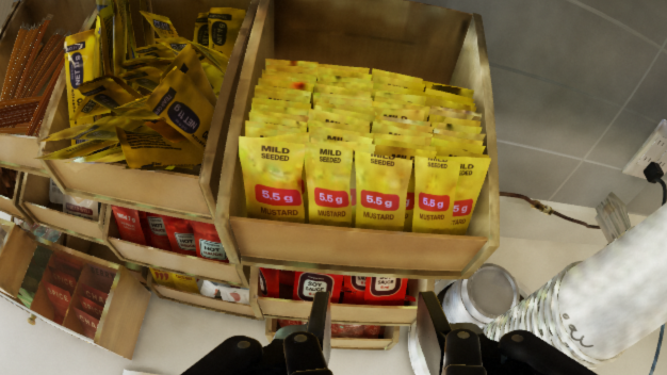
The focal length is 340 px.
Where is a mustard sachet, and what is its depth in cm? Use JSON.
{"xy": [377, 190], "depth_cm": 19.2}
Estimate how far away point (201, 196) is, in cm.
20.5
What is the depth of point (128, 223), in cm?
29.1
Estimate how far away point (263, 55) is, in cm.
21.6
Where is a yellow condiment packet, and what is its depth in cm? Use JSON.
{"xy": [181, 115], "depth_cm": 17.4}
